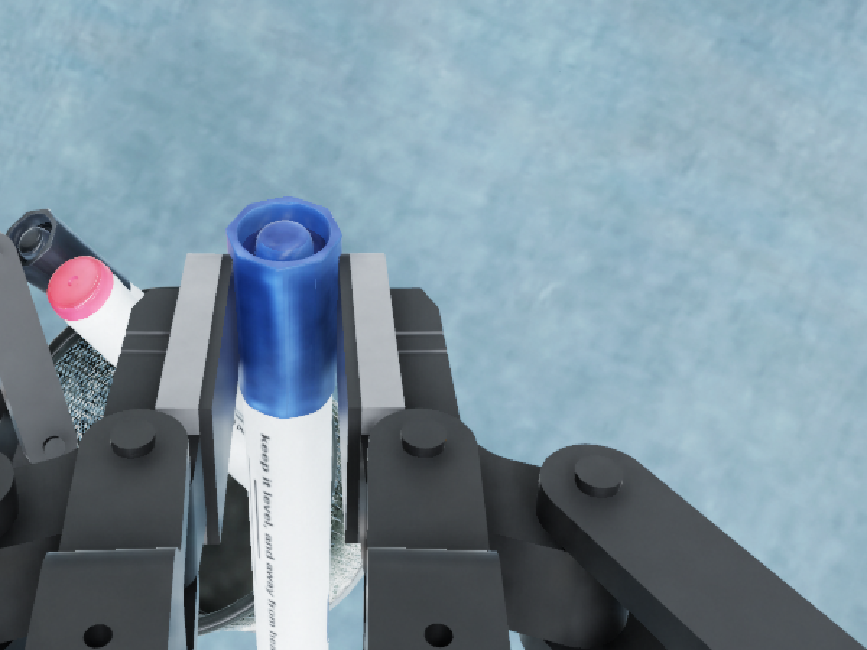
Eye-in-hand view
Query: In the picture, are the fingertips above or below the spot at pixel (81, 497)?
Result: Above
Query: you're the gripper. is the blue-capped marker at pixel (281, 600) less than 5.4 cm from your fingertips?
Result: No
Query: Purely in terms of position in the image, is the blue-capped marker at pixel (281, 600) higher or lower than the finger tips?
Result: Lower
